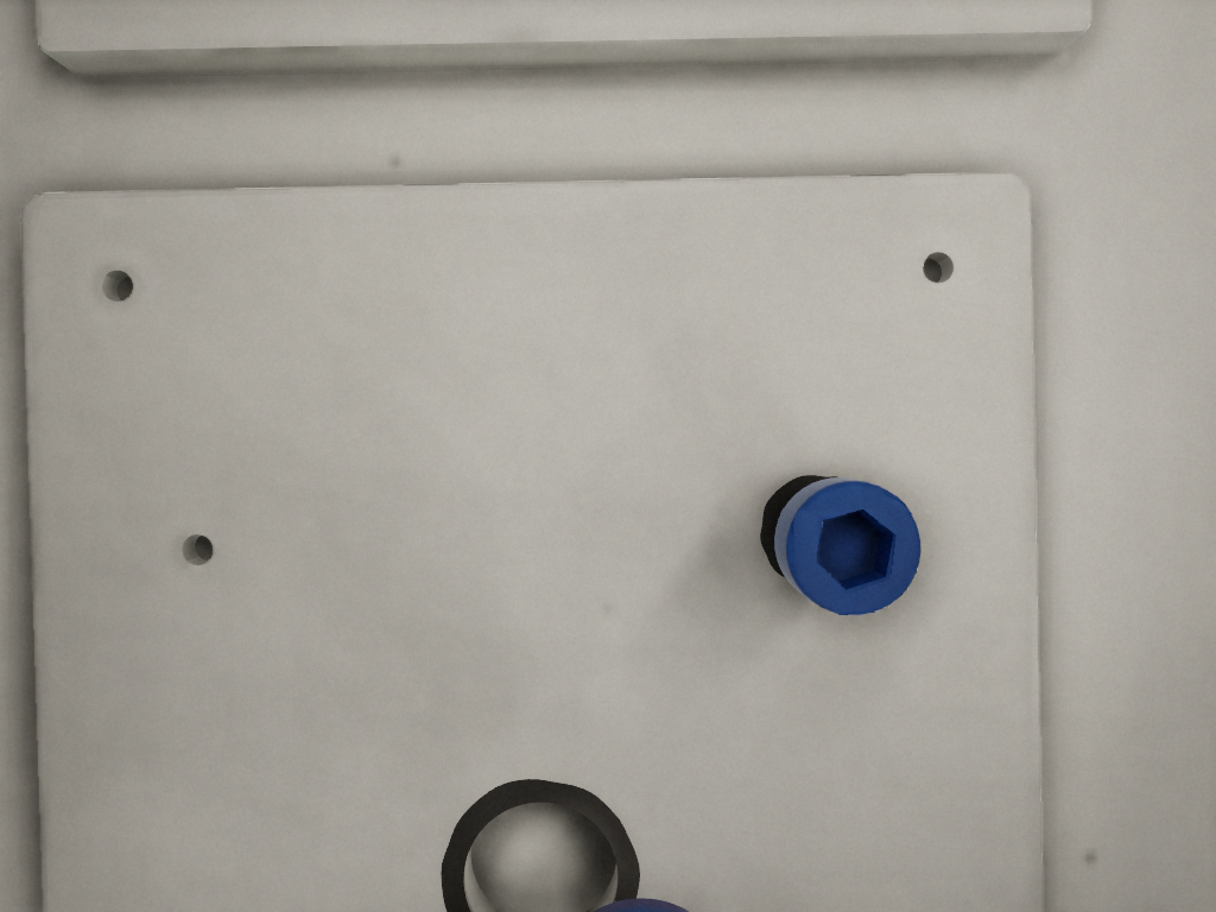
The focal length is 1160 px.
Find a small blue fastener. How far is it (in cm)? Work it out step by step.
Pixel: (847, 520)
Edge pixels: (792, 497), (904, 591)
Span in pixels = √((904 − 792)² + (591 − 497)²) = 146 px
Physical span ≈ 1.4 cm
Depth = focal length × physical span ÷ span in pixels = 1160 × 1.4 ÷ 146 = 11.1 cm
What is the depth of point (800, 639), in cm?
12.8
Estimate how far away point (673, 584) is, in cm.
12.8
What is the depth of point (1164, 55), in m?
0.137
